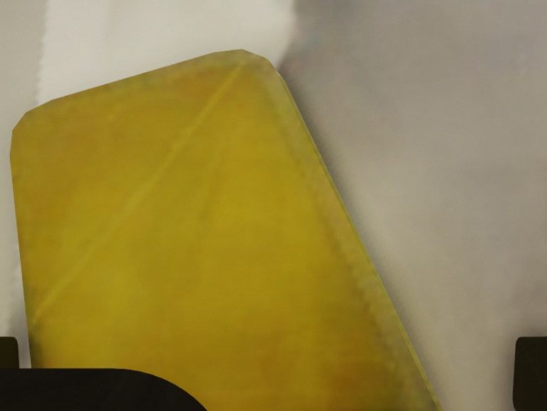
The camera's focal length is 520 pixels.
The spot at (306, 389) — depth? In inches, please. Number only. 3.9
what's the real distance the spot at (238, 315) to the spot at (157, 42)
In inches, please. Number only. 3.3
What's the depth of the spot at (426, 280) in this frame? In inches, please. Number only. 5.0
